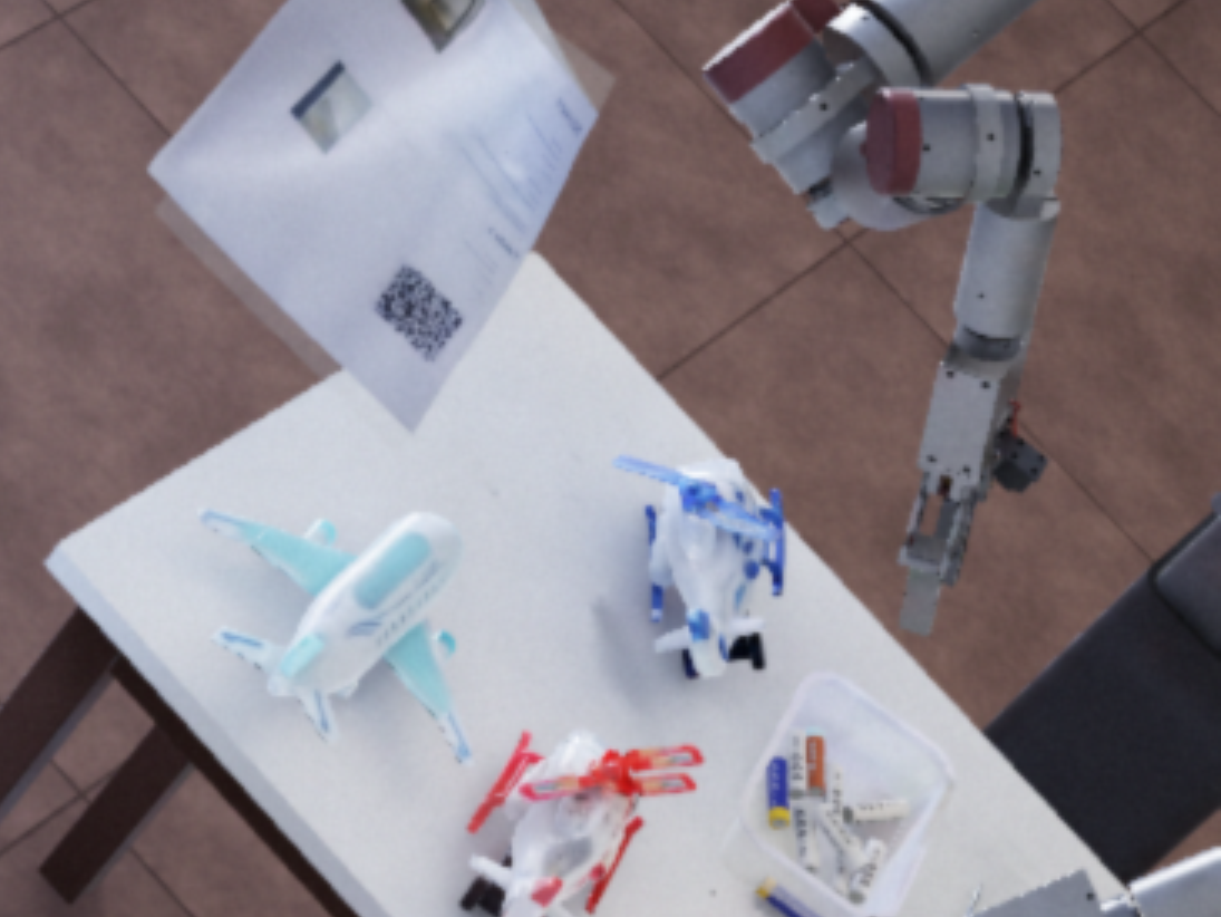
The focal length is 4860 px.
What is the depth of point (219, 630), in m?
2.987
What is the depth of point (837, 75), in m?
3.184
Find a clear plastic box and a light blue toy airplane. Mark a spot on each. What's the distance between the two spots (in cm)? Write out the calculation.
Clear plastic box: pixel (904, 758), depth: about 323.5 cm
Light blue toy airplane: pixel (352, 627), depth: about 301.8 cm
Offset in the image plane: about 37.8 cm
Depth offset = 323.5 - 301.8 = 21.7 cm
Straight-line distance = sqrt(offset in the image plane^2 + depth offset^2) = sqrt(37.8^2 + 21.7^2) = 43.6 cm
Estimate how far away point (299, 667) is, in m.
2.981
